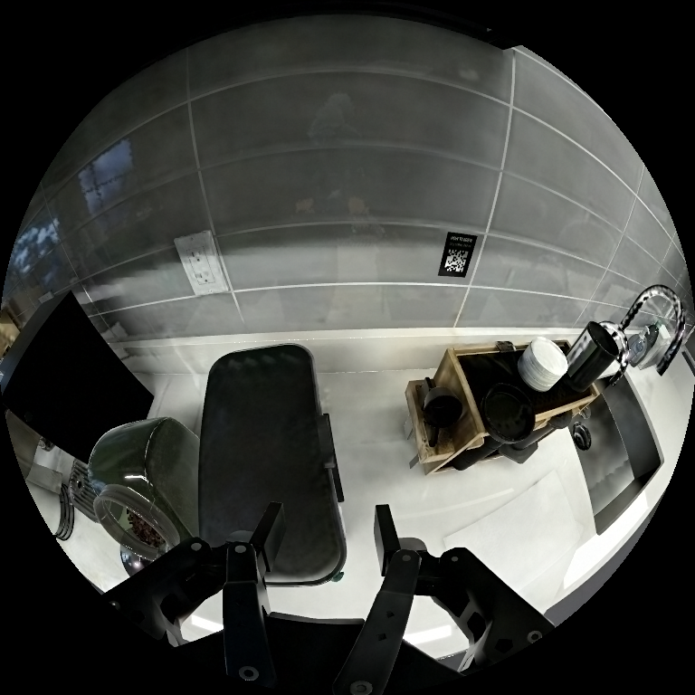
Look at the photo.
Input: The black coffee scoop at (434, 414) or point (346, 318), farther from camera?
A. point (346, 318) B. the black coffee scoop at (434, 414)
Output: A.
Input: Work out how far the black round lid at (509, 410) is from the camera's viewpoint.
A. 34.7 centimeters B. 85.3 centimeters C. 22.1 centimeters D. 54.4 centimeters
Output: C.
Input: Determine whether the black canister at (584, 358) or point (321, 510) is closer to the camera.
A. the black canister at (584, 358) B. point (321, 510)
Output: B.
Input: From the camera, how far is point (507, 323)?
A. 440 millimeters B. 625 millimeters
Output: A.
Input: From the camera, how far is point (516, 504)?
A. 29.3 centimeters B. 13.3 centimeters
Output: A.
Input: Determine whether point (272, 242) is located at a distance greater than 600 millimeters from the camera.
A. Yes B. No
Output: B.
